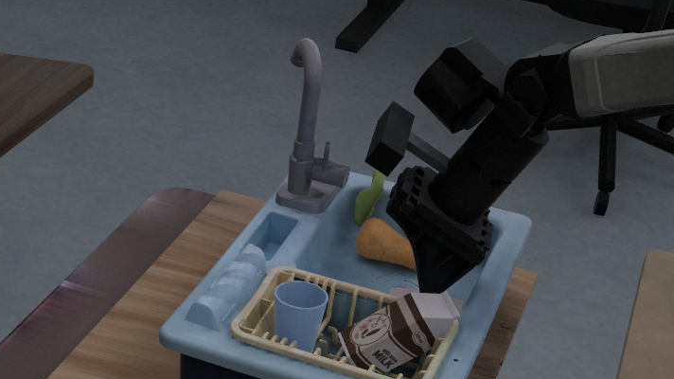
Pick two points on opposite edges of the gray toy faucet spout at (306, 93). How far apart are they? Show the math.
Physical size ≈ 12.4 cm
Endpoints: (305, 38), (308, 161)
Size in pixels = √((308 - 305)² + (161 - 38)²) = 123 px
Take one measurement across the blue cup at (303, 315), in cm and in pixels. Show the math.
Physical size ≈ 4.4 cm
Endpoints: (274, 307), (321, 321)
Size in pixels = √((321 - 274)² + (321 - 307)²) = 49 px
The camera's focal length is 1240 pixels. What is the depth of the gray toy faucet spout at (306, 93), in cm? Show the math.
Depth = focal length · physical size / size in pixels = 1240 · 12.4 / 123 = 125.0 cm
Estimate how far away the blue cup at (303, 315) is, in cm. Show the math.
Depth = focal length · physical size / size in pixels = 1240 · 4.4 / 49 = 111.3 cm
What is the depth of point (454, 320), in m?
1.15
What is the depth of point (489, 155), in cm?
110.6
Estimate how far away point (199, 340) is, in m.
1.11
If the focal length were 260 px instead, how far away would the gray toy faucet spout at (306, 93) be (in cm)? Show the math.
Depth = focal length · physical size / size in pixels = 260 · 12.4 / 123 = 26.2 cm
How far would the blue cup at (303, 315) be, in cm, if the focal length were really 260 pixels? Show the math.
Depth = focal length · physical size / size in pixels = 260 · 4.4 / 49 = 23.3 cm
